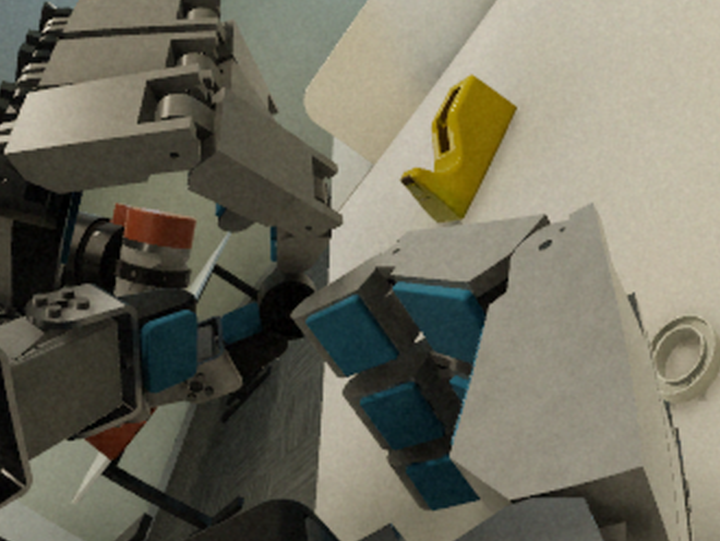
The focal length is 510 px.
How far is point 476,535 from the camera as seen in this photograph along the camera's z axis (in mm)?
46

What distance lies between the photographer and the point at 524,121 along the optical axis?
505 millimetres

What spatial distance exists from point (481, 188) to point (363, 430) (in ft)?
0.868

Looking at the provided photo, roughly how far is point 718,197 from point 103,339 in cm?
29.0

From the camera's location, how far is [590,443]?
0.047 metres

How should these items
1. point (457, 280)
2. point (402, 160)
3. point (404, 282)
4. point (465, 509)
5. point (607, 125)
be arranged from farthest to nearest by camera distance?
1. point (402, 160)
2. point (607, 125)
3. point (465, 509)
4. point (404, 282)
5. point (457, 280)

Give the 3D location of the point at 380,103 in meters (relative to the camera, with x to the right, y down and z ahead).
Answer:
(0.044, -0.316, 0.943)

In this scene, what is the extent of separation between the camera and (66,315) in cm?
10.7

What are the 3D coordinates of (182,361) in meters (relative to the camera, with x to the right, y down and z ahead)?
(-0.049, 0.026, 0.137)

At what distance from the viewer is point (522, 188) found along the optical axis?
0.440 meters

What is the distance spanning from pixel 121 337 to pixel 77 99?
0.073m

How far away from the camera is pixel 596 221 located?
83 mm

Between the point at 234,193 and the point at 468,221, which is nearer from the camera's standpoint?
the point at 234,193

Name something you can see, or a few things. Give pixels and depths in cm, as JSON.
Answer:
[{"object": "empty tape core", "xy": [692, 391], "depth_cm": 19.0}, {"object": "yellow tape dispenser", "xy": [461, 151], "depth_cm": 50.9}]

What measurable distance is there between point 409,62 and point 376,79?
0.072 m

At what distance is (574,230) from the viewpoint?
0.086 meters

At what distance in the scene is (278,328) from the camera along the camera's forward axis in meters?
0.205

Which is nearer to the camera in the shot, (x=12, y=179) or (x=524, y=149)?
(x=12, y=179)
